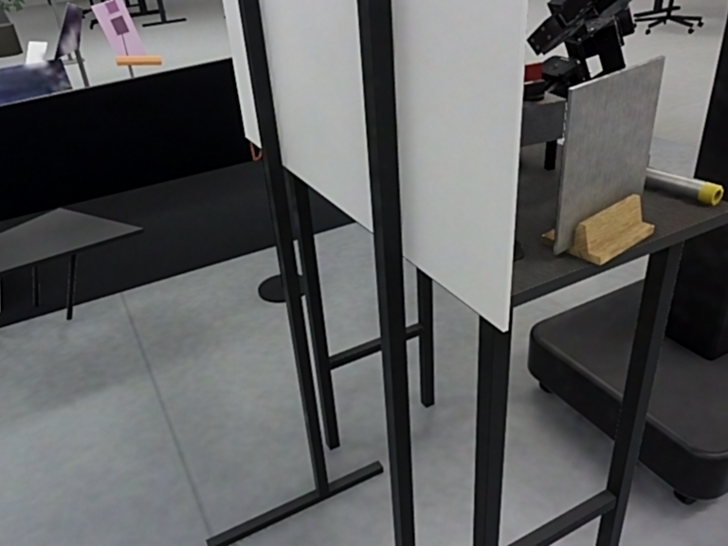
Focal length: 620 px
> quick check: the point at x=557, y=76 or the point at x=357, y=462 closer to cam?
The point at x=557, y=76.
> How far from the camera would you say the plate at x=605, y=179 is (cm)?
About 71.5 centimetres.
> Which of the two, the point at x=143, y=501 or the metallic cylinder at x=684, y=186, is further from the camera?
The point at x=143, y=501.
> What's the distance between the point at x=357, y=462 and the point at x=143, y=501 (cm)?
About 54.1 centimetres.
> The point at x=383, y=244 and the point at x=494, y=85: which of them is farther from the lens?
The point at x=383, y=244.
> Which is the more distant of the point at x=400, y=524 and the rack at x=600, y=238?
The point at x=400, y=524.
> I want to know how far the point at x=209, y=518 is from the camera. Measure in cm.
About 147.1 centimetres.
